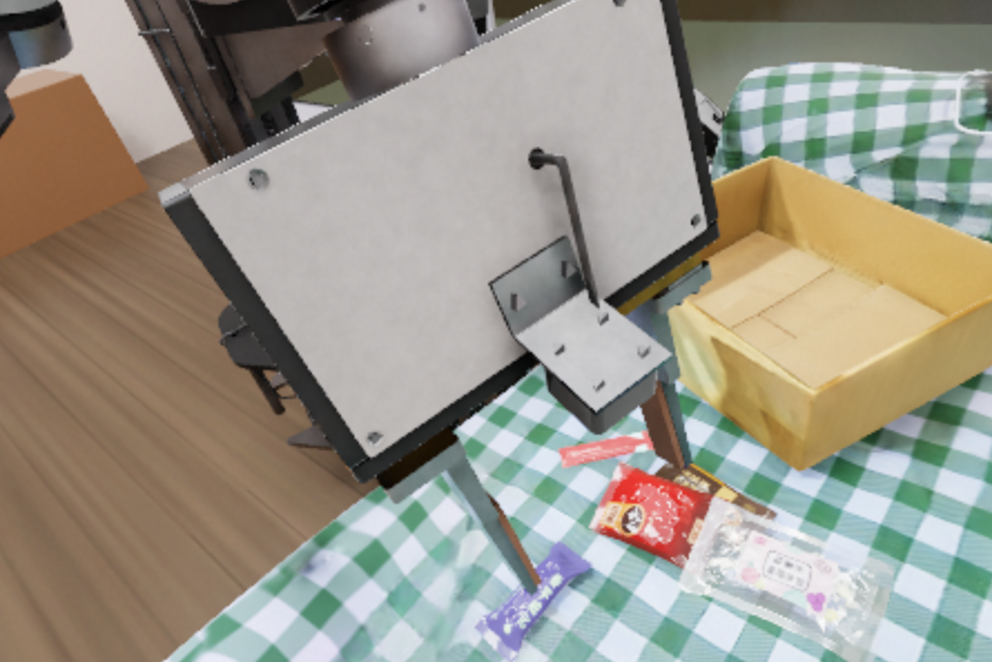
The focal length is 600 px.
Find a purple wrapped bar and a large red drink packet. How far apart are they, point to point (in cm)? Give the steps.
Purple wrapped bar: pixel (562, 562), depth ≈ 52.0 cm
Large red drink packet: pixel (658, 531), depth ≈ 52.9 cm
Gap across the image ≈ 8.9 cm
Depth gap = 52.9 - 52.0 = 0.9 cm
Total distance = sqrt(gap across the image^2 + depth gap^2) = sqrt(8.9^2 + 0.9^2) = 8.9 cm
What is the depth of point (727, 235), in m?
0.79
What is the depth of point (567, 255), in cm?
17.0
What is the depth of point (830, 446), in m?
0.56
